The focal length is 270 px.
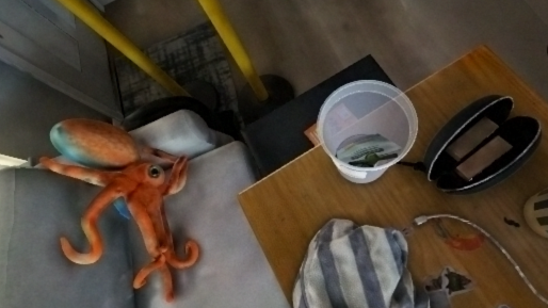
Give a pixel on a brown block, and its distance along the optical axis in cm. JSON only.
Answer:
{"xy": [499, 144], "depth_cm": 36.0}

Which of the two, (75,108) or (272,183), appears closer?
(272,183)

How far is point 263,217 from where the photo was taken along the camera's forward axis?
1.482 ft

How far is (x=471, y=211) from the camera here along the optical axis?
36.9 centimetres

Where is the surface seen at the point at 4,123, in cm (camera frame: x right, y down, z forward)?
(-103.8, -11.6, 116.0)

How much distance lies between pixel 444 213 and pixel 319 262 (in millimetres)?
203

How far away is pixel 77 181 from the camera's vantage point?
103.0 cm

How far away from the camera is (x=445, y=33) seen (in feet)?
4.77

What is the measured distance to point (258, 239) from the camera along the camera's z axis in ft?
1.45

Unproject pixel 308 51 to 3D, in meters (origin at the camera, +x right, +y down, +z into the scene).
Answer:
(0.218, -0.614, 1.653)

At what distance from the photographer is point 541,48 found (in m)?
1.29

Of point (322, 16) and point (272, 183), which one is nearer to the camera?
point (272, 183)

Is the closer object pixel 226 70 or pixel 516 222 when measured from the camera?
pixel 516 222

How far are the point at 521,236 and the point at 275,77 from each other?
4.762 feet

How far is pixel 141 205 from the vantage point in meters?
0.91

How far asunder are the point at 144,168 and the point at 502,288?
3.318 feet

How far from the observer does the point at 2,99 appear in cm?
119.7

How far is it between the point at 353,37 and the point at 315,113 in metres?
0.81
